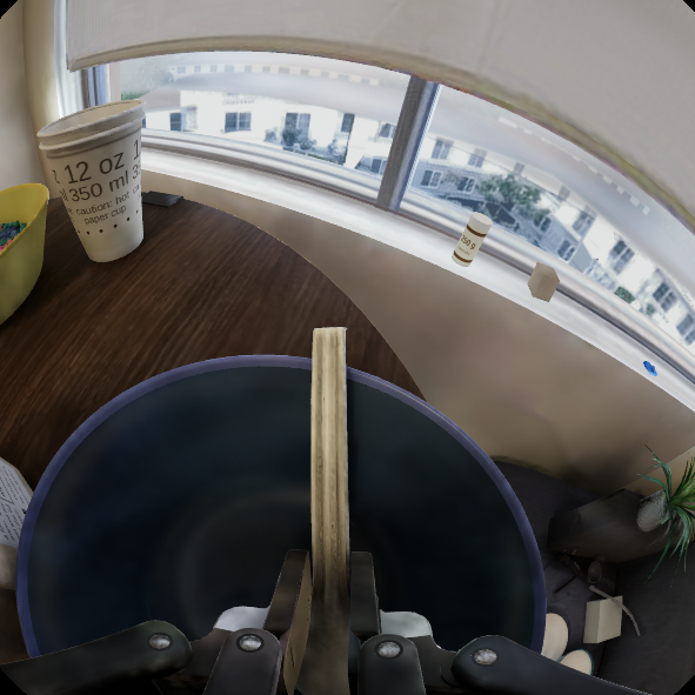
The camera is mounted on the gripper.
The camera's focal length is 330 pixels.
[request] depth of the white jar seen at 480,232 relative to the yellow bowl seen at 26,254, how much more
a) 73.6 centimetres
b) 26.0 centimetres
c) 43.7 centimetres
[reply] c
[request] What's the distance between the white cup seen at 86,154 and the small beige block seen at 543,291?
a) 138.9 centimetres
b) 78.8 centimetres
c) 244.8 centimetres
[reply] b
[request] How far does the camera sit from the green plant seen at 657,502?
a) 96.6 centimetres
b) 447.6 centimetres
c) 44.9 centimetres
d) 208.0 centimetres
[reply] c
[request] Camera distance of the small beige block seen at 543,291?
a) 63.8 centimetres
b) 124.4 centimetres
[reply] a
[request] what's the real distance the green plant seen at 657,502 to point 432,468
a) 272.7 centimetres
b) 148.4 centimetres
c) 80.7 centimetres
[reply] c
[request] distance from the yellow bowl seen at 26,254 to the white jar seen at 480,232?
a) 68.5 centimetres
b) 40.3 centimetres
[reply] a
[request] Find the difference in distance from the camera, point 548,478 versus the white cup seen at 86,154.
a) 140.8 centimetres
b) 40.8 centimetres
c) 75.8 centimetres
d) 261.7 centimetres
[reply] c
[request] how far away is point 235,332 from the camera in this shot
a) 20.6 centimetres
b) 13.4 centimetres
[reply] a
